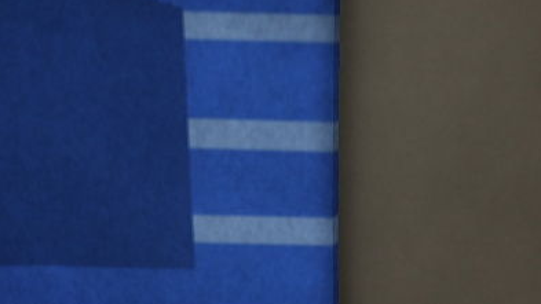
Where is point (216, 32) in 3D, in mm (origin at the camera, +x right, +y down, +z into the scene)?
(-12, -29, 126)

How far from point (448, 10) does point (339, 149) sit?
0.044m

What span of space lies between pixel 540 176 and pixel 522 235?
1.7 centimetres

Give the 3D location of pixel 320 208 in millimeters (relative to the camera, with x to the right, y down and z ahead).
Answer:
(13, 14, 129)

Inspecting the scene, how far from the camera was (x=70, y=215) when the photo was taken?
145 millimetres

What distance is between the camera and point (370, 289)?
13.6 cm

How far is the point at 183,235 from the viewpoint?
0.139 m

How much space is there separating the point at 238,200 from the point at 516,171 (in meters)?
0.072

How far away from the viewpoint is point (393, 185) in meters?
0.129

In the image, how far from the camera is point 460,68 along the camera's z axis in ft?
0.390

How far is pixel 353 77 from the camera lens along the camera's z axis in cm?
12.5

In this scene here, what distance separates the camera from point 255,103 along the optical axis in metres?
0.127

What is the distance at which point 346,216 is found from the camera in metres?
0.134

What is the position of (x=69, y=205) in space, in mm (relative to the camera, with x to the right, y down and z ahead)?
(-50, 14, 144)

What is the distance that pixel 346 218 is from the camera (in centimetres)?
13.4
